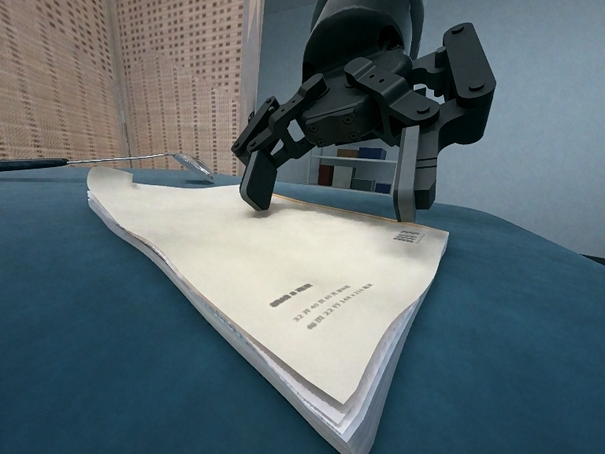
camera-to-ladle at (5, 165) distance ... 8.4 inches
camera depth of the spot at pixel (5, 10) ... 15.4 inches
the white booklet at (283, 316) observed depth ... 1.9 inches
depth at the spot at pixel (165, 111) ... 24.0 inches
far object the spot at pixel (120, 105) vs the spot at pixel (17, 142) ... the spot at pixel (120, 105)
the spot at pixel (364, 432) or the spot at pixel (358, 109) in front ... the spot at pixel (364, 432)
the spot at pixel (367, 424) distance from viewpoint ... 1.3 inches
